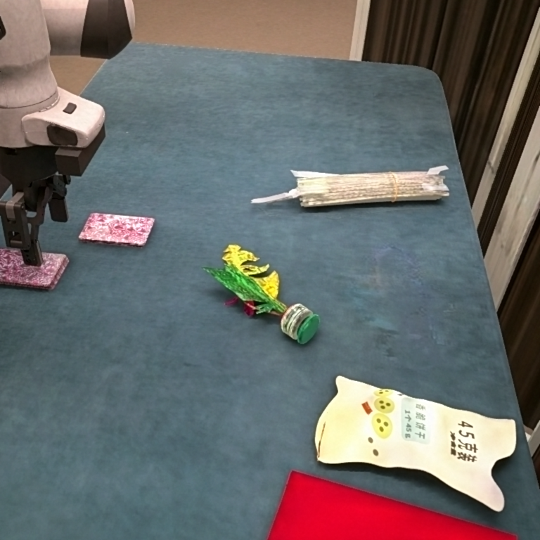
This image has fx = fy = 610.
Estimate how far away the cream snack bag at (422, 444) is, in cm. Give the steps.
Physical span: about 17.0 cm
Edge pixels: (319, 418), (494, 463)
Span in pixels = sqrt((494 - 319)^2 + (463 - 418)^2) = 181 px
Distance from the camera = focal length * physical span / span in pixels = 610 * 17.0 / 181 = 57.3 cm
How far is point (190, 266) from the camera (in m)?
0.810
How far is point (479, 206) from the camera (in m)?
1.530
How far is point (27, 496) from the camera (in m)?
0.564
